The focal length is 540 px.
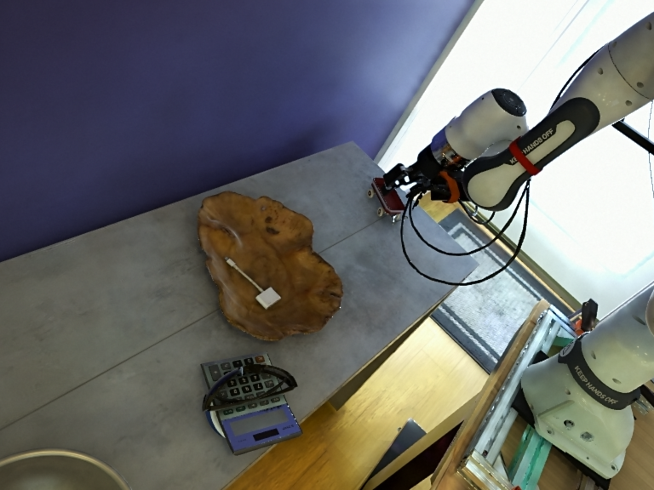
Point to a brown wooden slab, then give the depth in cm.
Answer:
(226,226), 97.7 cm

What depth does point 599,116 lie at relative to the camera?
0.776m

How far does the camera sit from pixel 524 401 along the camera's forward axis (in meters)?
0.940

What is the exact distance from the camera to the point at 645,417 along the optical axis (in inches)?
43.92

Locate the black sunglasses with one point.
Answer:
(263, 368)

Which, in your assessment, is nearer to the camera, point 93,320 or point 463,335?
point 93,320

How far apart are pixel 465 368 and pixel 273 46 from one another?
1557 mm

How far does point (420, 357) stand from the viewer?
2.025 metres

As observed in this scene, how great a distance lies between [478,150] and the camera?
3.240 feet

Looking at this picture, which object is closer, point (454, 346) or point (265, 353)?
point (265, 353)

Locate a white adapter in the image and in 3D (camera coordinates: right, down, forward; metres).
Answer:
(267, 302), at (-0.098, 0.096, 0.918)

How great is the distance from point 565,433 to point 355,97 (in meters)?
0.847

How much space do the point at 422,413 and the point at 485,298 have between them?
0.738 meters

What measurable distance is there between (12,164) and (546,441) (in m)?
0.907

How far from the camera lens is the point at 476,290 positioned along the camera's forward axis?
240.3 cm

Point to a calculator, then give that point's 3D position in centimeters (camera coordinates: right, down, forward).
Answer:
(264, 431), at (-8.3, 25.0, 73.6)

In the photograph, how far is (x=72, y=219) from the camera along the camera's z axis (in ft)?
2.860

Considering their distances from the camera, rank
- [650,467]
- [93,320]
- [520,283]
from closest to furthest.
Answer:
[93,320] < [650,467] < [520,283]

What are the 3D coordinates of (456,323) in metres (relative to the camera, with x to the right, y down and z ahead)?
(0.537, 0.325, 2.214)

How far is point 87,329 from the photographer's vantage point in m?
0.791

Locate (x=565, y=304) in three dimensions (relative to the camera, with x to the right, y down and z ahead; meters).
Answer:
(1.184, 0.297, 2.624)
